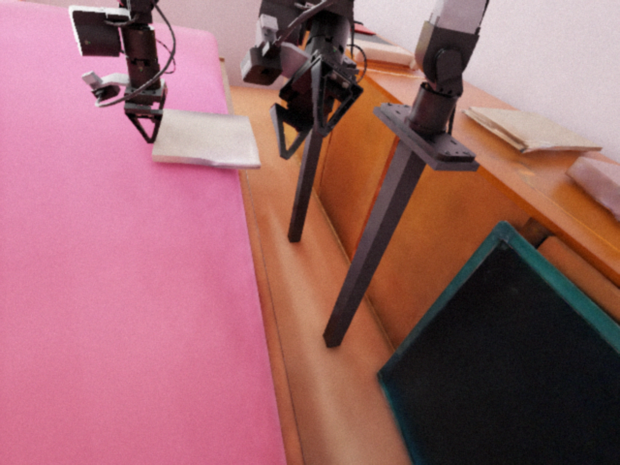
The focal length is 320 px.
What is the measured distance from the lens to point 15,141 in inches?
24.25

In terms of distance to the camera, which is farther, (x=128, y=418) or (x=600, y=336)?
(x=600, y=336)

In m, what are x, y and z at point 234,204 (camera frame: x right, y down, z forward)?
(-0.145, -0.053, 0.614)

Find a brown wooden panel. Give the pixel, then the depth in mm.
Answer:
(594, 289), 447 mm

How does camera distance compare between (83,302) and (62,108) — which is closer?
(83,302)

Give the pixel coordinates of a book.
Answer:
(181, 143)

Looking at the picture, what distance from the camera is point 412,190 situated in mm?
595

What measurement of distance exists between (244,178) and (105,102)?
39.9cm

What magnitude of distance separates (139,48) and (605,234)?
86.0 cm

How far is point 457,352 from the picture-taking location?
64.9cm

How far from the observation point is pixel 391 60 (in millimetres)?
1172

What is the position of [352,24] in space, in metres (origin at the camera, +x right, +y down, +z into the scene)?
(0.105, -0.515, 0.787)

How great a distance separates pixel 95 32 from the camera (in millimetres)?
533

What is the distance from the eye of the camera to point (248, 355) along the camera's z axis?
390mm

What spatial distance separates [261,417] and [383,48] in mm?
1254

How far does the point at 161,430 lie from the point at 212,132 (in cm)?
62.7

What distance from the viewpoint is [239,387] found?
35.5 cm

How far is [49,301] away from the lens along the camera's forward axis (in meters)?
0.386
